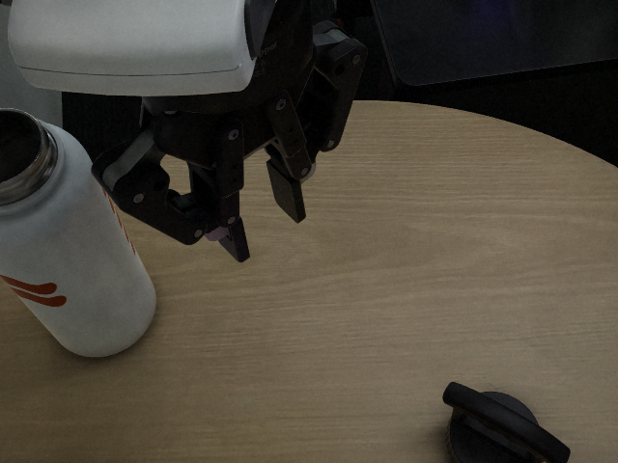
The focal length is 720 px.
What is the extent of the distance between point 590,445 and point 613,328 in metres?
0.102

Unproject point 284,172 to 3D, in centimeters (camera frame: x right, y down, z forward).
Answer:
(-1.3, -3.0, 36.6)

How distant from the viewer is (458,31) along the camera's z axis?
0.747 meters

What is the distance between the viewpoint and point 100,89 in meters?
0.192

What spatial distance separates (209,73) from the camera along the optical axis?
7.27 inches

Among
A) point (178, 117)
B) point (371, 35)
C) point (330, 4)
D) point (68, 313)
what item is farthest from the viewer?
point (371, 35)

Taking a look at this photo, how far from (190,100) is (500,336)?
1.331ft

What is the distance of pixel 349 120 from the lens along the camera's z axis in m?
0.707

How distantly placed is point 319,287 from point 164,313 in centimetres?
13.3

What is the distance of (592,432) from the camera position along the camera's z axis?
1.798 feet

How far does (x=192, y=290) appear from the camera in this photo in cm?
61.8

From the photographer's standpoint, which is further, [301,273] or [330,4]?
[330,4]

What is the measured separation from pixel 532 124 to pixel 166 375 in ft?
3.944

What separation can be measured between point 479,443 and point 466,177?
253 millimetres

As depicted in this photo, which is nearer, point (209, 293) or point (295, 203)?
point (295, 203)

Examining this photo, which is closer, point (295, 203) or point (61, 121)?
point (295, 203)

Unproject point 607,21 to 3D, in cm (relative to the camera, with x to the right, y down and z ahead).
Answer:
(31.3, -22.0, 75.0)

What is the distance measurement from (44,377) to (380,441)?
10.86 inches

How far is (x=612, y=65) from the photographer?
73.2cm

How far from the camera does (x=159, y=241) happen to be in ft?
2.112

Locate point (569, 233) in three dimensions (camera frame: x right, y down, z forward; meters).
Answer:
(0.231, 0.002, 0.635)

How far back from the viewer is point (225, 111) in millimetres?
268

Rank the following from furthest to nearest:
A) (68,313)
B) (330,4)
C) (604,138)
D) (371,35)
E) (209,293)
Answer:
(371,35) > (604,138) > (330,4) > (209,293) > (68,313)
